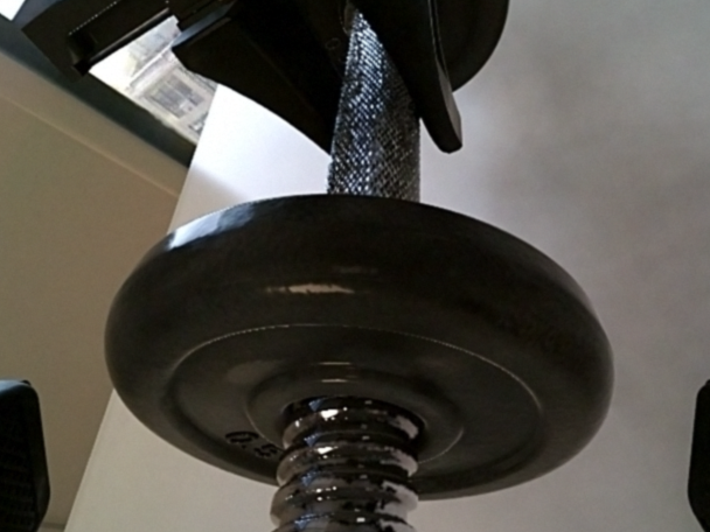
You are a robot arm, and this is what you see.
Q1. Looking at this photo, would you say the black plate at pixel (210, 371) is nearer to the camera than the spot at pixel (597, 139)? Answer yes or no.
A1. yes

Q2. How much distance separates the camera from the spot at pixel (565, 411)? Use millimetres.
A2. 87 millimetres

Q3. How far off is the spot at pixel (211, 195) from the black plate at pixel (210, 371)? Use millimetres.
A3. 381 millimetres

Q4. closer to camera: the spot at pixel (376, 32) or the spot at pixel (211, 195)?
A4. the spot at pixel (376, 32)

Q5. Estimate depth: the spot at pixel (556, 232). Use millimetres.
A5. 209 millimetres

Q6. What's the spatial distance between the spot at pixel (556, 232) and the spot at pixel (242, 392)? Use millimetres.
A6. 152 millimetres

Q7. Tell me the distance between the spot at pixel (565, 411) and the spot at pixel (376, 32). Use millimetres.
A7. 103 millimetres

